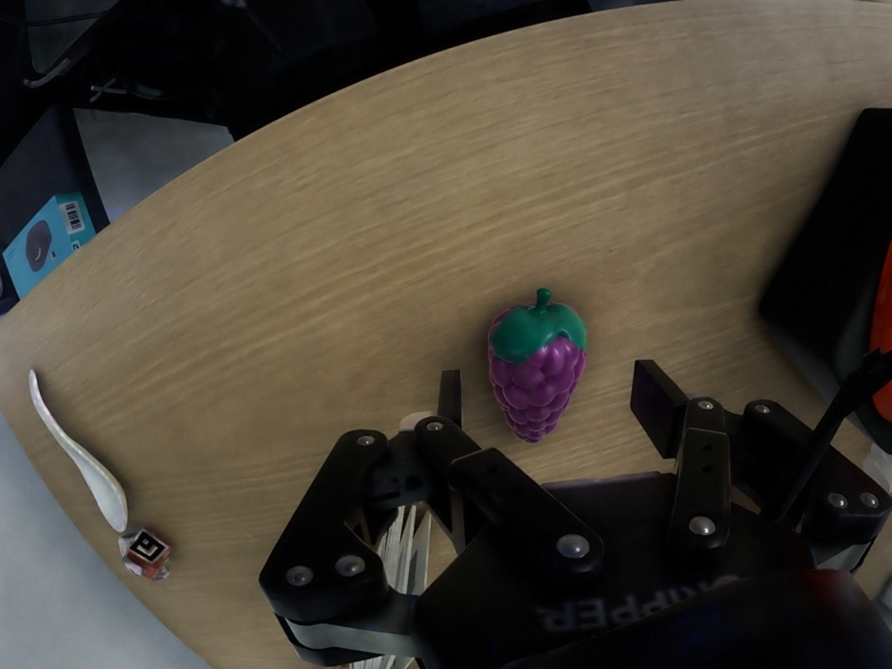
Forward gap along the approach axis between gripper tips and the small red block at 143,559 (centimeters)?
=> 1.8 centimeters
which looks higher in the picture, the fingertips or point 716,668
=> the fingertips
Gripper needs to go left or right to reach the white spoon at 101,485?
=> left
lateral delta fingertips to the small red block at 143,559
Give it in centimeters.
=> 27.6 centimeters to the left
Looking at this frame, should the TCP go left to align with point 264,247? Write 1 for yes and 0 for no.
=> 1
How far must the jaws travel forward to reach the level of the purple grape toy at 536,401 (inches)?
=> 0.3 inches
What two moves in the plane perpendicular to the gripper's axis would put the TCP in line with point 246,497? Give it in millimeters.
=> 173 millimeters to the left, then 114 millimeters down
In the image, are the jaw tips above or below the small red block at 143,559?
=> above
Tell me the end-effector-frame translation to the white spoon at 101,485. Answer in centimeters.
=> 31.1 centimeters to the left, then 12.4 centimeters down, then 3.8 centimeters forward
